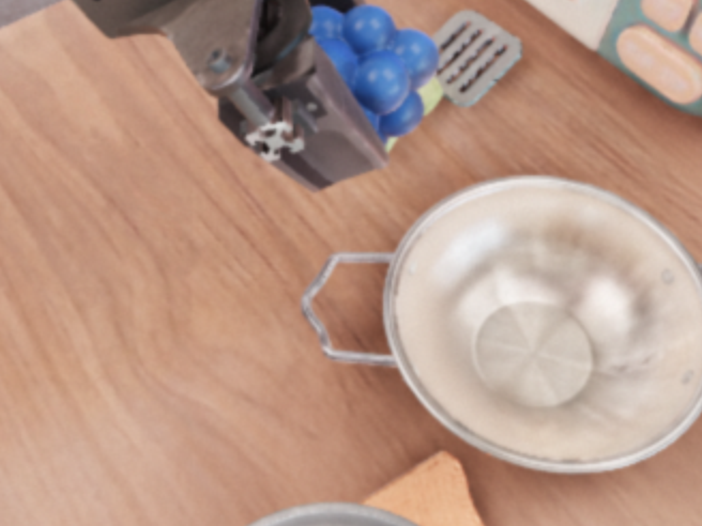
What distance is the point at 602,360 from the camera at in meters?
Answer: 0.302 m
Camera distance of the silver metal pan near 581,326 in meters?
Answer: 0.309 m
I'd like to know how much farther the point at 339,142 is than the point at 182,48 from where the camera is. Answer in meters.
Answer: 0.035 m
Looking at this photo, what's the depth of the point at 512,253 in meters?
Answer: 0.315 m
Is the point at 334,43 nearer to the camera than the point at 544,313, or the other way round?
Answer: the point at 334,43
how far between the silver metal pan near 581,326 and the point at 334,43
Answer in meters.
Answer: 0.126 m
